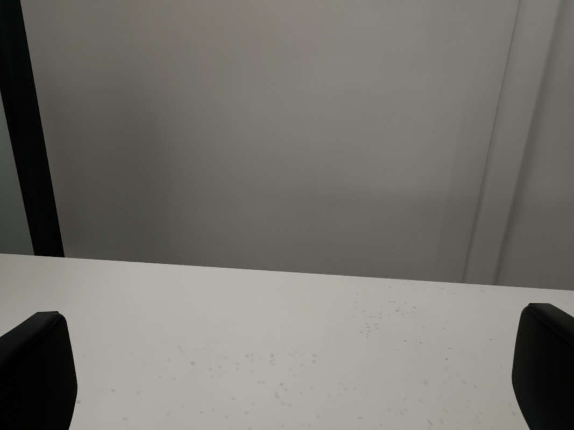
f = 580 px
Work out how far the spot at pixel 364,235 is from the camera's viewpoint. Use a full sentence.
In camera coordinates, the spot at pixel 364,235 has a depth of 44.8 inches.
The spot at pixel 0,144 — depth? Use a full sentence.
In camera coordinates, the spot at pixel 0,144 has a depth of 43.3 inches.
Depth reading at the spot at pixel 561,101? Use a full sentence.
As far as I can tell, the spot at pixel 561,101 is 39.1 inches from the camera.
